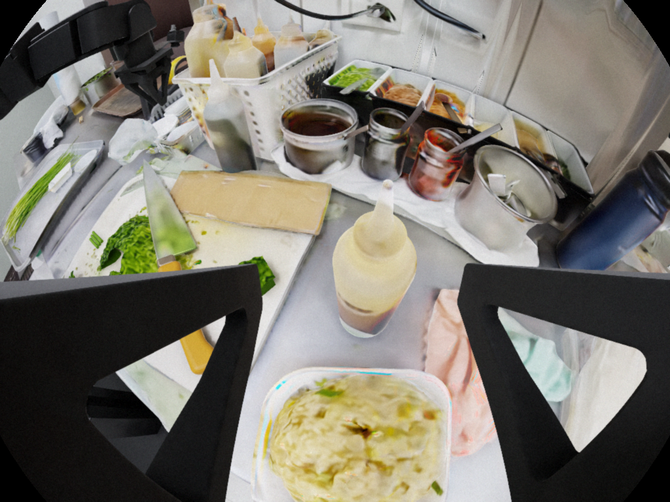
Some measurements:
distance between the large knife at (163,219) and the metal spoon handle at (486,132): 41.3 centimetres
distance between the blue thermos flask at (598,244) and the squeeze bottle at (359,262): 33.0 centimetres
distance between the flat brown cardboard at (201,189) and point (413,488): 40.3 centimetres
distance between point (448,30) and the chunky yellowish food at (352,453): 53.9 centimetres
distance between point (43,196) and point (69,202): 20.1 centimetres
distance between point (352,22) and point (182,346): 53.1 centimetres
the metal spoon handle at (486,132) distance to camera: 25.4 centimetres
